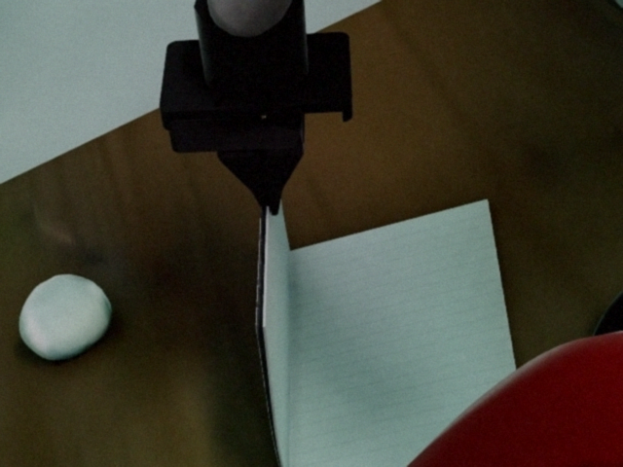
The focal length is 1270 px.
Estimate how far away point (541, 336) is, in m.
0.792
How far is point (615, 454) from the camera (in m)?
0.375
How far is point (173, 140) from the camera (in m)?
0.677
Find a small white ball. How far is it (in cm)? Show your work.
Position in the image: (71, 318)
Endpoints: (32, 349), (96, 285)
Span in pixels = √((96 − 32)² + (349 − 285)²) = 91 px
Physical span ≈ 6.5 cm
Depth = focal length × physical span ÷ span in pixels = 1270 × 6.5 ÷ 91 = 90.7 cm
